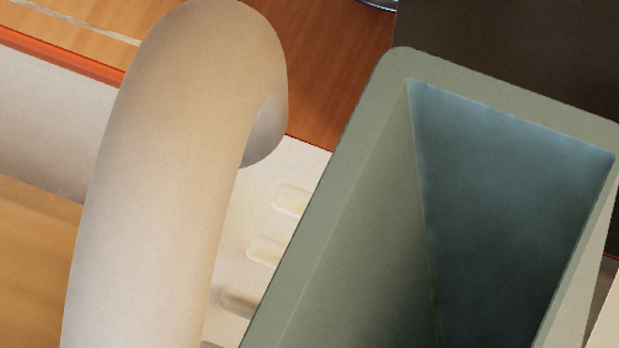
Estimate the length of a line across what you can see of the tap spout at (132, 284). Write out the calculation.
Actual size ≈ 2.6 cm
Endpoints: (70, 266), (206, 307)
Apparent size = √((206 − 70)² + (307 − 266)²) = 142 px
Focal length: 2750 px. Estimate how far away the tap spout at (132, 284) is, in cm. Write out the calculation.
Depth = focal length × actual size / apparent size = 2750 × 2.6 / 142 = 50.4 cm
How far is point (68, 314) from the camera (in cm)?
51.5
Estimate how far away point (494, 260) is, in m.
0.616
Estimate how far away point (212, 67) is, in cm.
52.1
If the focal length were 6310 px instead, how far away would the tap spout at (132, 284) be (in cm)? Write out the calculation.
Depth = focal length × actual size / apparent size = 6310 × 2.6 / 142 = 115.5 cm
